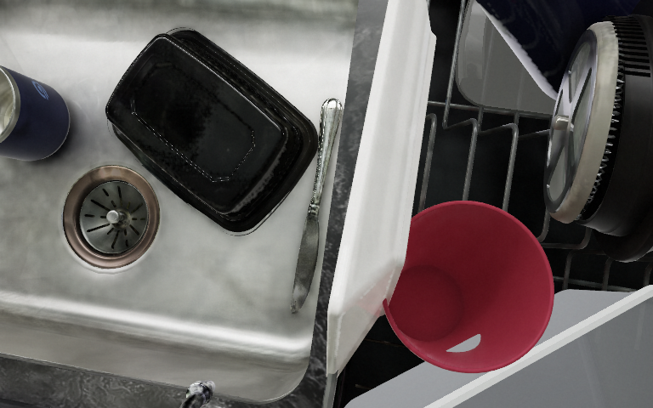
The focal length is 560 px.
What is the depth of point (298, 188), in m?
0.59
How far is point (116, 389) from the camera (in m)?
0.46
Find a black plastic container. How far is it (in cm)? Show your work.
Location: (244, 175)
Edge pixels: (130, 64), (288, 193)
Apparent size = sqrt((288 - 130)^2 + (193 - 64)^2) = 204 px
True size: about 20.9 cm
Distance = focal length * true size / apparent size = 560 * 20.9 / 204 = 57.4 cm
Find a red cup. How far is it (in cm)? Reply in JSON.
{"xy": [443, 305], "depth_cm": 36.1}
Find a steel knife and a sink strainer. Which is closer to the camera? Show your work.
Steel knife: pixel (308, 262), depth: about 58.5 cm
Sink strainer: pixel (116, 206), depth: about 65.2 cm
Compare the depths: 58.5 < 65.2
Closer: steel knife
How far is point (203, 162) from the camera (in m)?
0.56
